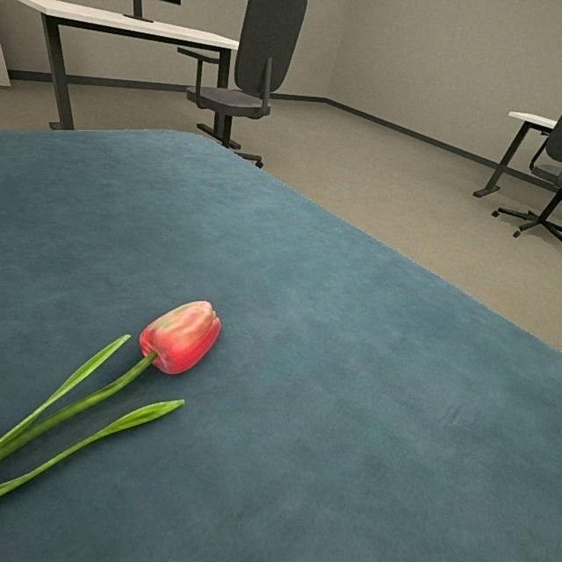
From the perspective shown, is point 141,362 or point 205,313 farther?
point 205,313

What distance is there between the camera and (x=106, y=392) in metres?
0.158

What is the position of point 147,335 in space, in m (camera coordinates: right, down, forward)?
(-0.072, 0.029, 0.180)

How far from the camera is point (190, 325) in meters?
0.186

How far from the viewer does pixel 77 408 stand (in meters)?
0.149

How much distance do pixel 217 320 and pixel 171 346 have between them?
0.122 ft

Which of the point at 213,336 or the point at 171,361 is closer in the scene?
the point at 171,361

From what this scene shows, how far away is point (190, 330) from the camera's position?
0.184 meters

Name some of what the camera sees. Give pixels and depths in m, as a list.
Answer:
- tulip [191,332]: 0.184 m

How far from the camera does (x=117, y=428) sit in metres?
0.156

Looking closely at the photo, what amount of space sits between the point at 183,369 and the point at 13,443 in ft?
0.250

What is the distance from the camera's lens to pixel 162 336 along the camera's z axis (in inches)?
6.96

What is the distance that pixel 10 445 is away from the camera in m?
0.135

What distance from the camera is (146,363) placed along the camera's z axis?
176 millimetres

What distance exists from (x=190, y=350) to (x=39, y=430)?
0.235ft

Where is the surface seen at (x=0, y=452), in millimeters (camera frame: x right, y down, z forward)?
(-112, 69, 133)

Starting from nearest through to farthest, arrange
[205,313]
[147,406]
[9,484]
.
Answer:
[9,484] → [147,406] → [205,313]
